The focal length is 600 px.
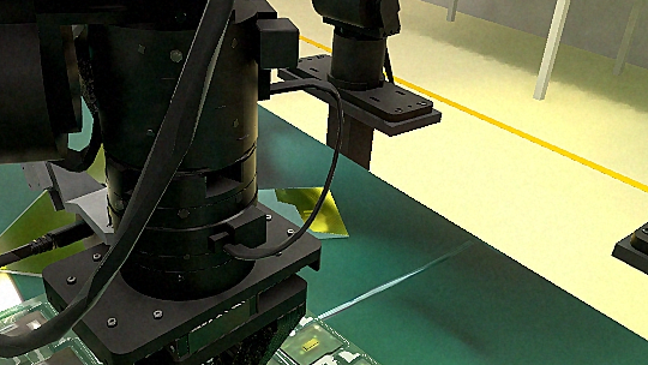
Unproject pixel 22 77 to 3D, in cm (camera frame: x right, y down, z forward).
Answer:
(-8.9, -3.1, 17.7)

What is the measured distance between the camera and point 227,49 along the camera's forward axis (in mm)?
192

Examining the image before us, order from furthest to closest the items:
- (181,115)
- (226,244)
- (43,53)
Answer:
(226,244)
(43,53)
(181,115)

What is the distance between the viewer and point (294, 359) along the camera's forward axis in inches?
13.60

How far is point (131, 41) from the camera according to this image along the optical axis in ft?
0.597

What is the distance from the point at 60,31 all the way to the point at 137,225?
9.1 centimetres

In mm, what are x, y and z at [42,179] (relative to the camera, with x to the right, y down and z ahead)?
(-131, -1, 281)

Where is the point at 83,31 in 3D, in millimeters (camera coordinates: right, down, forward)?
(-154, -97, 386)

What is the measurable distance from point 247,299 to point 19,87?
0.116 meters

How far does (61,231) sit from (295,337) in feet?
0.485

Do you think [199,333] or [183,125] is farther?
[199,333]

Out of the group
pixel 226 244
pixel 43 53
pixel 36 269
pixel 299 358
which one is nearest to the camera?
pixel 43 53

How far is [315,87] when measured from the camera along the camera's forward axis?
0.225m

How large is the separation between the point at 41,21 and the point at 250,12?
6.5 centimetres

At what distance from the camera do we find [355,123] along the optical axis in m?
0.726

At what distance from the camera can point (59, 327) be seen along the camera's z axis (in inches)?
5.55

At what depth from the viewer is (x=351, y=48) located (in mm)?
676

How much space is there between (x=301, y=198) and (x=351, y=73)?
8.92 inches

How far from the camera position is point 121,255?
124mm

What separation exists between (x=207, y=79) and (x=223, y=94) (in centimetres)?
8.8

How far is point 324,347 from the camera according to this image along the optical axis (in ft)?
1.166

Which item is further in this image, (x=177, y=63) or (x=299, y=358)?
(x=299, y=358)

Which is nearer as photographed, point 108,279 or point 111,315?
point 108,279
